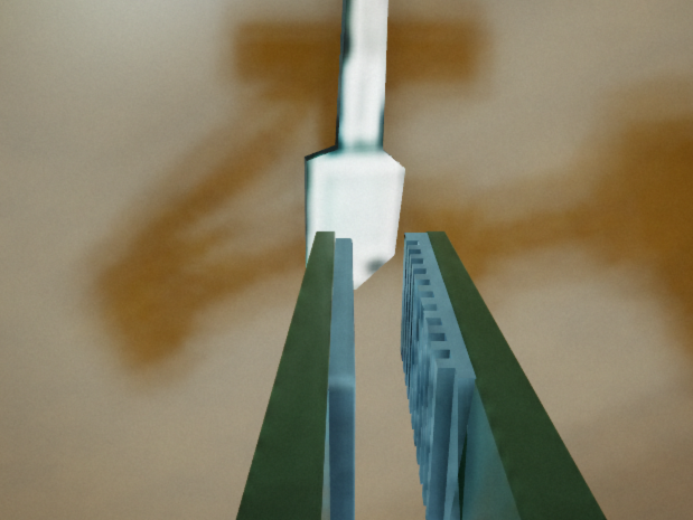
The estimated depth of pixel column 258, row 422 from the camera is 0.250 m.
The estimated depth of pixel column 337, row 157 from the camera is 0.149 m.
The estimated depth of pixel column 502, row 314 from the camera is 0.229 m.
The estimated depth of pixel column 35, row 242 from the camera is 0.216 m.
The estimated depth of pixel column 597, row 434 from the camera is 0.253 m.
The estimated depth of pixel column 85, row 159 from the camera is 0.204 m.
